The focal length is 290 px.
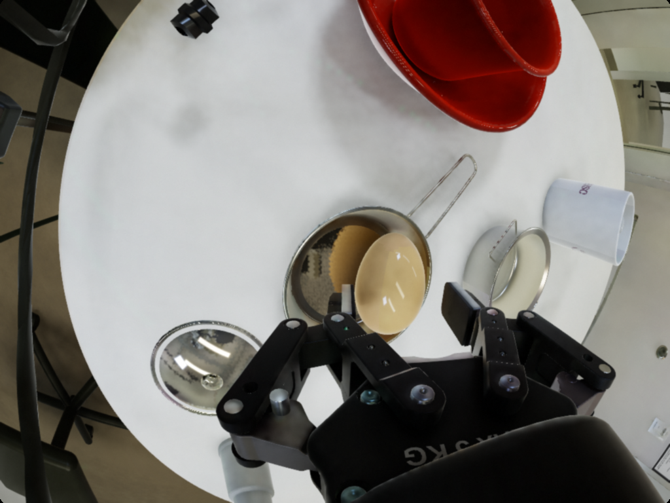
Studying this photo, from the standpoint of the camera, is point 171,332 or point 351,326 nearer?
point 351,326

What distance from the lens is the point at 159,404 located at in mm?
170

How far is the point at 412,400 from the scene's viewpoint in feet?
0.209

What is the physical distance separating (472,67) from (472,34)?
29 millimetres

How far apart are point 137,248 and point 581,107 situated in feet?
1.681

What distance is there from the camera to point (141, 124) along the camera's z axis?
12.2 centimetres

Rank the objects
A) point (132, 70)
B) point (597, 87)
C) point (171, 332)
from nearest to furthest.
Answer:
point (132, 70) < point (171, 332) < point (597, 87)

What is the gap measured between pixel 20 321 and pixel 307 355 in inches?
4.09

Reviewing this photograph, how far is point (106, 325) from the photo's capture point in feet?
0.467

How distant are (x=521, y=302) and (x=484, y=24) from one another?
0.248m

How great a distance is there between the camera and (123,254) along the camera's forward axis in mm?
137

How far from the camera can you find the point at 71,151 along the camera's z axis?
108 mm

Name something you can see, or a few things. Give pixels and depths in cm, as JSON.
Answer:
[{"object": "brown egg", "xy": [381, 308], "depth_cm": 16.0}, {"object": "white mug", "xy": [602, 236], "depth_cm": 19.3}]

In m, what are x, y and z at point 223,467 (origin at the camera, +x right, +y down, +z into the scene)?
(-0.093, 0.181, 0.180)

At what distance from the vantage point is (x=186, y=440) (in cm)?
18.7

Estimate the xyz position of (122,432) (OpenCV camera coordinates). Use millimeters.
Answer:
(-978, 833, 876)

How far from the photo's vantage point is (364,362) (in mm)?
83
